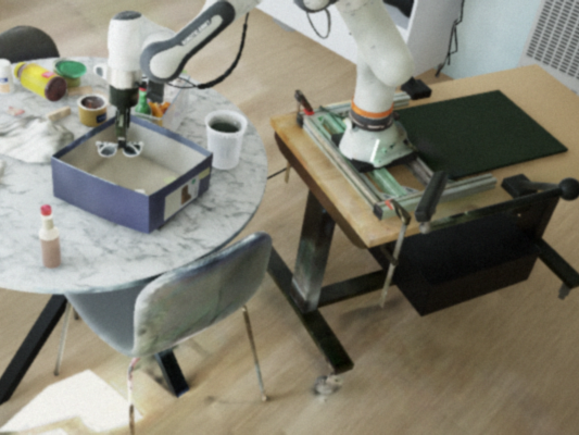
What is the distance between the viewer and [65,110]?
2.26m

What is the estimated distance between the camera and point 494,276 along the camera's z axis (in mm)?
2746

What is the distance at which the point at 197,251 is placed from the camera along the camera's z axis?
1916 mm

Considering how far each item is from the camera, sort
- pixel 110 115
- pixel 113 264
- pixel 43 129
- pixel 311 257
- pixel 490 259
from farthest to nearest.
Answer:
pixel 490 259 → pixel 311 257 → pixel 110 115 → pixel 43 129 → pixel 113 264

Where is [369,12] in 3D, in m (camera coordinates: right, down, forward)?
(0.202, -0.514, 1.918)

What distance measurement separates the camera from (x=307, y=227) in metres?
2.43

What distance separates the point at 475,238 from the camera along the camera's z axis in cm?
278.9

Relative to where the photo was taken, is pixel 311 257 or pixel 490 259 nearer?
pixel 311 257

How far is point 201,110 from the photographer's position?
238.4 centimetres

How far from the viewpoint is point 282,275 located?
2.76 metres

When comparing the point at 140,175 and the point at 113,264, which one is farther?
the point at 140,175

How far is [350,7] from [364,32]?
0.276 feet

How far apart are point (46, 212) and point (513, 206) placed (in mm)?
1055

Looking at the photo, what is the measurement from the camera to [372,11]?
6.296 feet

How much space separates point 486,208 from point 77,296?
44.56 inches

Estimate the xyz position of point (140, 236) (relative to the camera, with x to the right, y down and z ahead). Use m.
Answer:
(-0.376, 0.048, 1.931)

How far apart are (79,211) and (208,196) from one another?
0.34 meters

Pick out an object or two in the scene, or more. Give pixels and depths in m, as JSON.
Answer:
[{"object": "chair", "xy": [115, 312], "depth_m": 2.128}, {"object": "yellow bottle", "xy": [50, 82], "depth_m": 2.265}, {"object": "plastic cup", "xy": [225, 151], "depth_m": 2.124}, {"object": "striped cloth", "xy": [39, 145], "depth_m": 2.097}]
